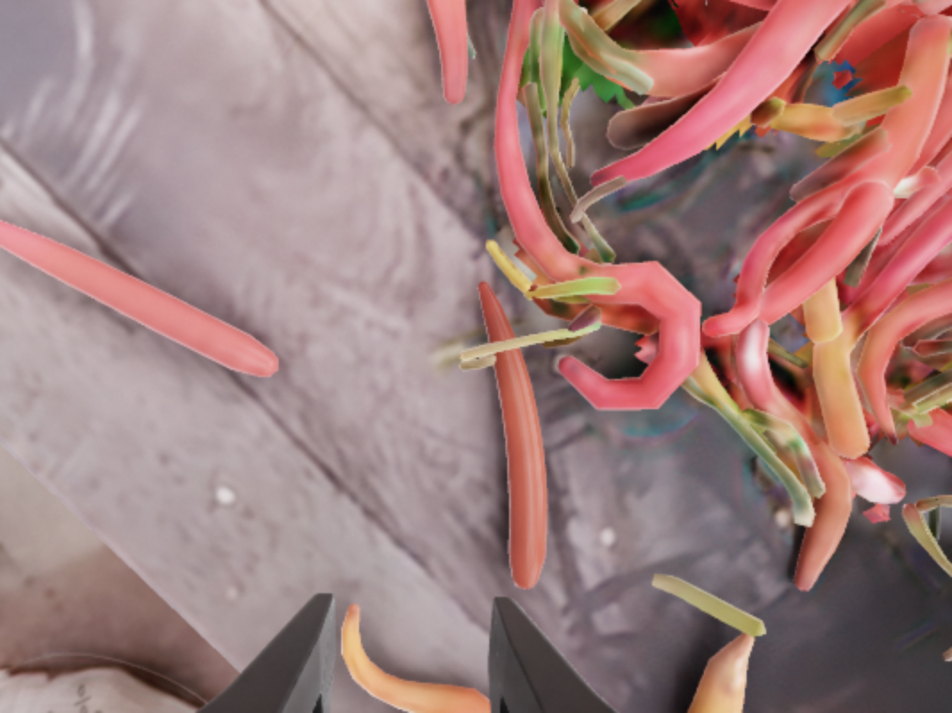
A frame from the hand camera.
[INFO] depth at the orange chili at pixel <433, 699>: 6.1 inches
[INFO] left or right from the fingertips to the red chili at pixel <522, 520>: right
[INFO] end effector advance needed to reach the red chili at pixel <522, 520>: 1.4 inches
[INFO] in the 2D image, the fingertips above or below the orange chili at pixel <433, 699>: above
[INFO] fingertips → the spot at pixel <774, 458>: 3.4 inches
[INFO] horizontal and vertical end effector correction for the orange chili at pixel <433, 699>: right 0.1 inches; down 1.8 inches
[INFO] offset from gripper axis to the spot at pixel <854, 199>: right 3.2 inches; up 2.5 inches
